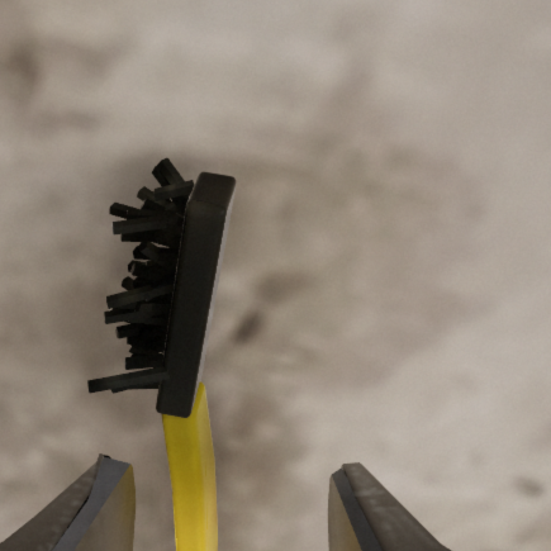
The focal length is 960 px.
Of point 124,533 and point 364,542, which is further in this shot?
point 124,533

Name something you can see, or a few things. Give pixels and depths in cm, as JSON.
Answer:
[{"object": "yellow handled brush", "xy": [174, 272], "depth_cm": 12.5}]

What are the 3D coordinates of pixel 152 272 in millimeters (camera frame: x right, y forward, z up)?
(-16, 128, 0)

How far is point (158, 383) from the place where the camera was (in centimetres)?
13.4

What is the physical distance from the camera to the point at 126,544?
13.9cm

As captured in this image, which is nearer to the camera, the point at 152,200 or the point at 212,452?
the point at 152,200

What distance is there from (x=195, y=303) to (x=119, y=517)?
0.105 feet

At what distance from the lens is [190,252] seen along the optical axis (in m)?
0.12

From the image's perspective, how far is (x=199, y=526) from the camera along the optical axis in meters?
0.16

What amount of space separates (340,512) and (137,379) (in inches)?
1.25

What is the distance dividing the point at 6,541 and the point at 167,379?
0.03 meters

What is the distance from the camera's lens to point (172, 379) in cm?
13.1

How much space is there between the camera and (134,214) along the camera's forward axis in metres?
0.12

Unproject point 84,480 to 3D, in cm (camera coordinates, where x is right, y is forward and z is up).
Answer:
(-2.5, 12.9, -2.7)

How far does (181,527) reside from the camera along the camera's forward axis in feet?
0.52

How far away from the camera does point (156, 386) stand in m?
0.14

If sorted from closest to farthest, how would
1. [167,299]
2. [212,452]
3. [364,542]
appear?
1. [364,542]
2. [167,299]
3. [212,452]
